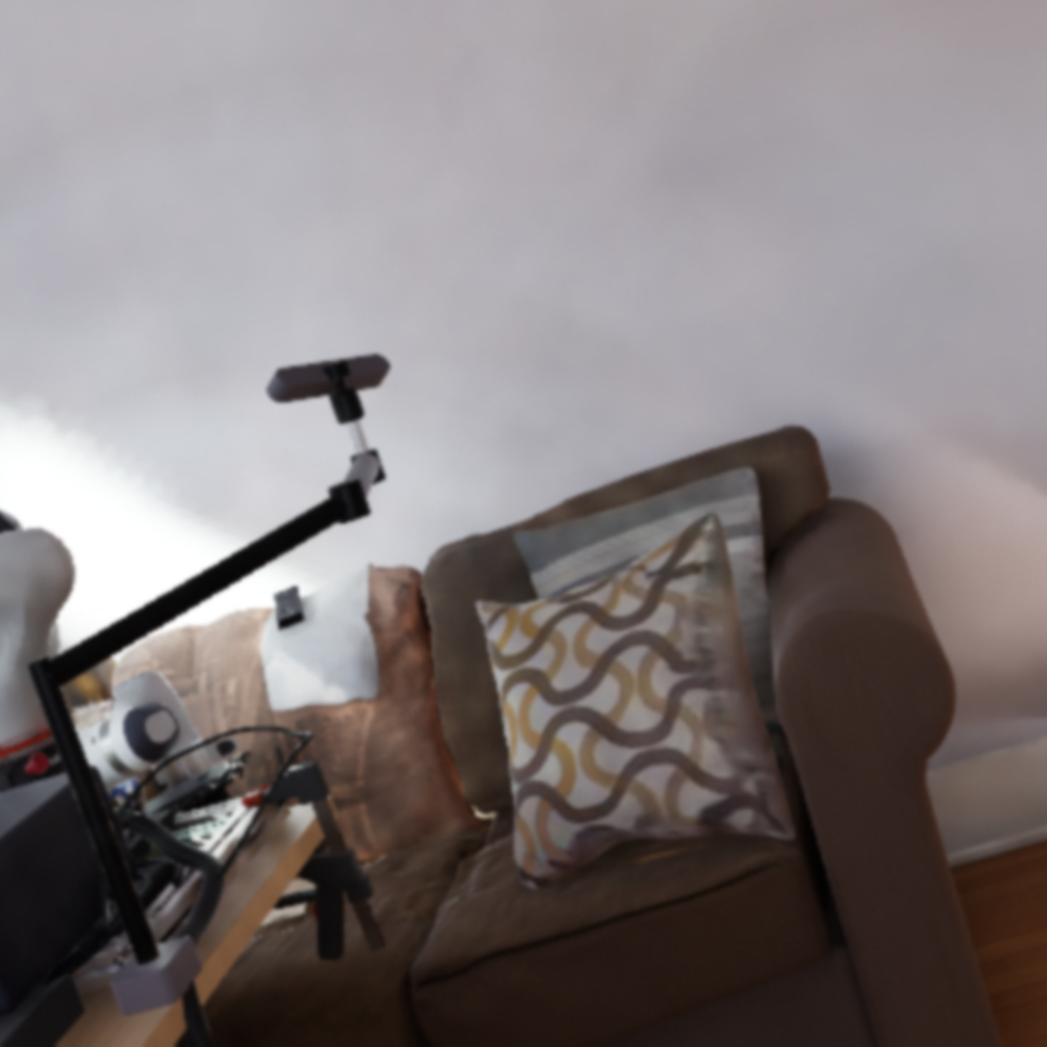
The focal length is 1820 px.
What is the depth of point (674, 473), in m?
2.973
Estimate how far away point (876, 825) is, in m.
2.307
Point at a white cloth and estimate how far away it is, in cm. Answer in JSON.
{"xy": [335, 653], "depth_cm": 293.7}
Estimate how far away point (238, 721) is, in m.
2.935
